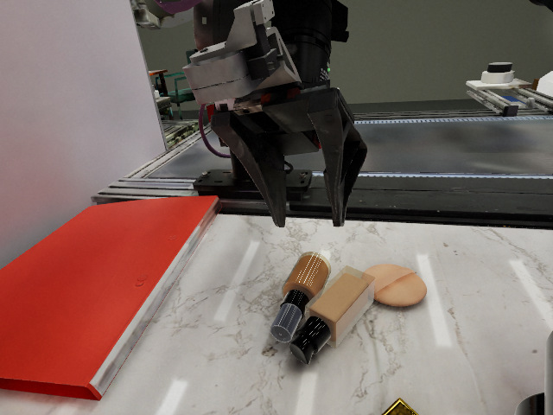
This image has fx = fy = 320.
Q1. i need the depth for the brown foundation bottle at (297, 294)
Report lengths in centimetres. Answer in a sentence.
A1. The brown foundation bottle at (297, 294) lies at roughly 29.4 centimeters from the camera.

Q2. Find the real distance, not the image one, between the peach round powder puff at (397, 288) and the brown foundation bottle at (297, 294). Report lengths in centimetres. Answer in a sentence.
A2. The direct distance between the peach round powder puff at (397, 288) and the brown foundation bottle at (297, 294) works out to 10.3 centimeters.

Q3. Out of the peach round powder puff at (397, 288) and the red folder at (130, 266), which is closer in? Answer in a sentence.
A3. The nearer to the camera, of the peach round powder puff at (397, 288) and the red folder at (130, 266), is the peach round powder puff.

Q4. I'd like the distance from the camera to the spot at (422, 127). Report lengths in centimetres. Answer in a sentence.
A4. The camera is separated from the spot at (422, 127) by 79.9 centimeters.

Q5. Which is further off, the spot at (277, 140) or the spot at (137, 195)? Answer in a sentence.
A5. Checking the spot at (277, 140) against the spot at (137, 195), the farther from the camera turns out to be the spot at (137, 195).

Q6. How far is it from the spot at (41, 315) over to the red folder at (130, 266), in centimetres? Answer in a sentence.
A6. The real-world distance between the spot at (41, 315) and the red folder at (130, 266) is approximately 9.1 centimeters.

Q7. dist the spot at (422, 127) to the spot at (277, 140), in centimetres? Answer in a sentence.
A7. Going straight from the spot at (422, 127) to the spot at (277, 140) covers 62.5 centimeters.

